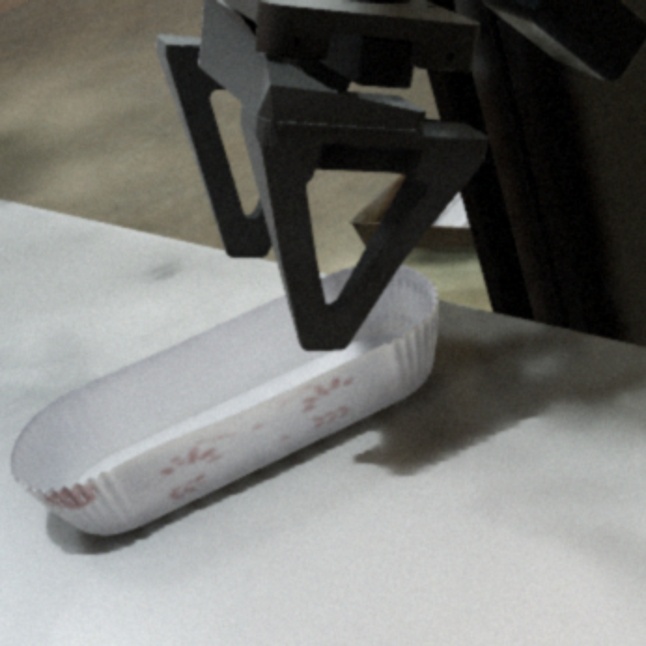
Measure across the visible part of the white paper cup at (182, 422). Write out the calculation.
Real size ≈ 15.2 cm
Edges: (30, 492), (438, 307)
Apparent size = sqrt((438 - 30)^2 + (492 - 307)^2) = 448 px
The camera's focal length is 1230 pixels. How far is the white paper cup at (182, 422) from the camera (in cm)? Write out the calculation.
Distance from the camera = focal length * real size / apparent size = 1230 * 15.2 / 448 = 41.7 cm
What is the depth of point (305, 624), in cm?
33.9
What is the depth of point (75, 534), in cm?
40.4
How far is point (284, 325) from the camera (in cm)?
44.7
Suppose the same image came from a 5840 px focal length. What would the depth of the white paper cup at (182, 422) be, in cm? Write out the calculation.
Distance from the camera = focal length * real size / apparent size = 5840 * 15.2 / 448 = 198.1 cm
